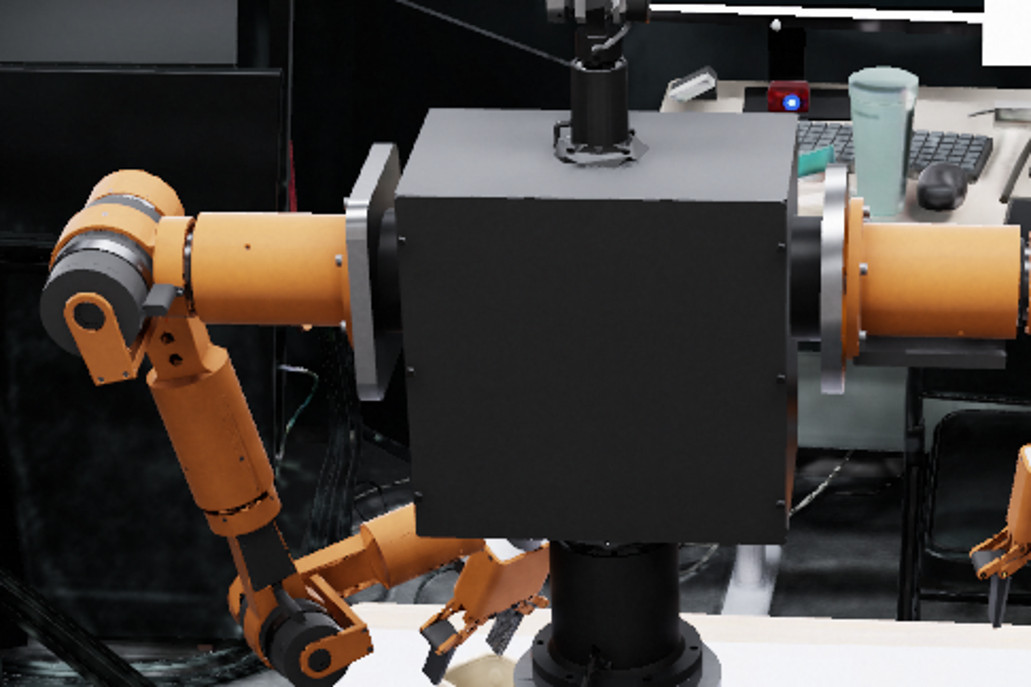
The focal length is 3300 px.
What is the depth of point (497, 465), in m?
2.415
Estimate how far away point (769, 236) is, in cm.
230.6
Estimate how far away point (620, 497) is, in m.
2.421
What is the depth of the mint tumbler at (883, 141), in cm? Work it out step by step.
True size ~ 18.3 cm
Opposite edges: (883, 67), (883, 215)
Size in pixels = 215 - 67 = 148 px
Depth = focal length * true size / size in pixels = 3300 * 18.3 / 148 = 408.0 cm
